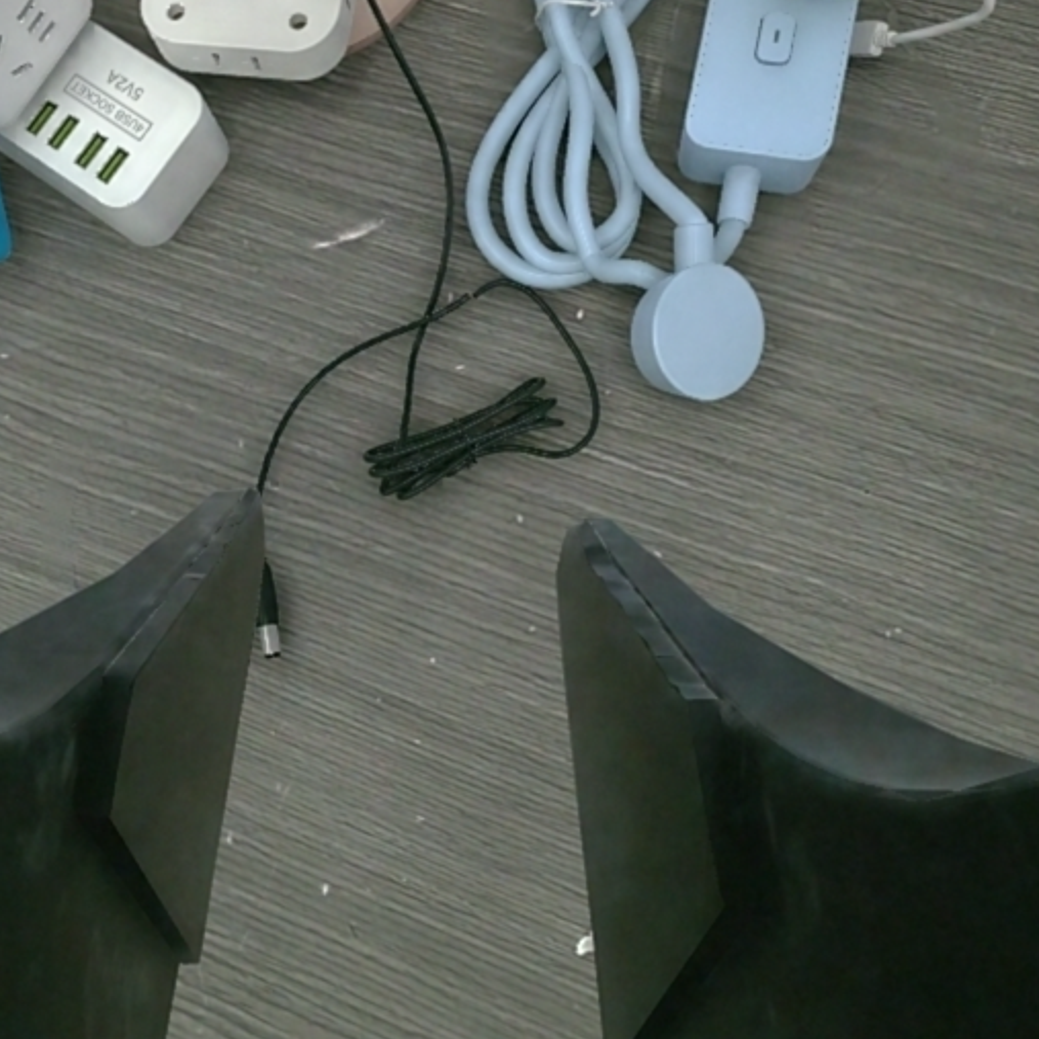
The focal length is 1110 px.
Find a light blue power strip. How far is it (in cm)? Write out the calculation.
Location: (792, 91)
Edge pixels: (700, 42), (844, 71)
Apparent size = sqrt((844 - 700)^2 + (71 - 42)^2) = 147 px
Real size: about 4.3 cm
Depth = focal length * real size / apparent size = 1110 * 4.3 / 147 = 32.5 cm
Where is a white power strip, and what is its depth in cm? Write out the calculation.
Location: (107, 134)
Edge pixels: (67, 196), (158, 63)
Apparent size = sqrt((158 - 67)^2 + (196 - 63)^2) = 161 px
Real size: about 5.5 cm
Depth = focal length * real size / apparent size = 1110 * 5.5 / 161 = 37.9 cm
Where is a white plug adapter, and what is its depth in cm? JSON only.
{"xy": [228, 17], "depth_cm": 34.6}
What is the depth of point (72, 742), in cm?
7.8
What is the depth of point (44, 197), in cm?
39.8
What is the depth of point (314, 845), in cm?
35.0
